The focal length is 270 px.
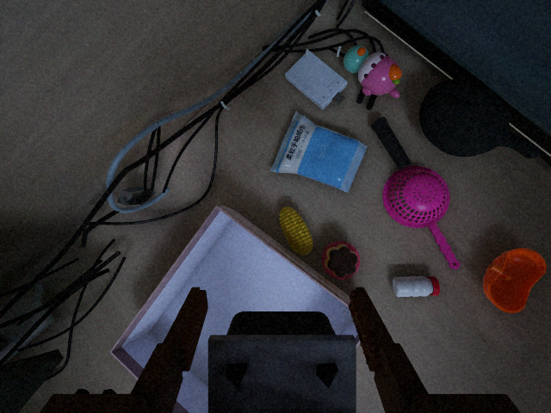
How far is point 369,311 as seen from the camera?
0.123m

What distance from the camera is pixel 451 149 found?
29.6cm

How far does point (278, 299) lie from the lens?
338mm

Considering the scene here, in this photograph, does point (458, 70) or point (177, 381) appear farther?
point (458, 70)

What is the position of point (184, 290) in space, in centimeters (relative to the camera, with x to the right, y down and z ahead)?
(-11.9, 11.0, 35.7)

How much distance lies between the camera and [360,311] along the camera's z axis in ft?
0.407

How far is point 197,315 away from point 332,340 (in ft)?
0.290

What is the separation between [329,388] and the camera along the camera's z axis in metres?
0.050

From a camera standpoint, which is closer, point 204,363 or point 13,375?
point 13,375

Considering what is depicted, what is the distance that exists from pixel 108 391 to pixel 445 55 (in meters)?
0.409

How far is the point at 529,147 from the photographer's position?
10.67 inches

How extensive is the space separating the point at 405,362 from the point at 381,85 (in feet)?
1.022

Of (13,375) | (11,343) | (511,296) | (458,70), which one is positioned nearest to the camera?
(13,375)

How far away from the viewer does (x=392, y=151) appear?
32.8cm

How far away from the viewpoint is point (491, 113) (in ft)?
0.895

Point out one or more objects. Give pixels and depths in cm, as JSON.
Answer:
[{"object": "small white box", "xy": [304, 74], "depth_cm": 36.2}, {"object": "blue tissue pack", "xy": [327, 162], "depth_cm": 32.5}, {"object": "pink toy strainer", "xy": [431, 224], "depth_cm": 32.2}, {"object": "orange plastic toy", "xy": [513, 289], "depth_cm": 29.6}]

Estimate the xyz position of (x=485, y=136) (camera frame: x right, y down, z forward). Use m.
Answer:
(0.212, -0.071, 0.277)

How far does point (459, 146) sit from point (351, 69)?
0.157 metres
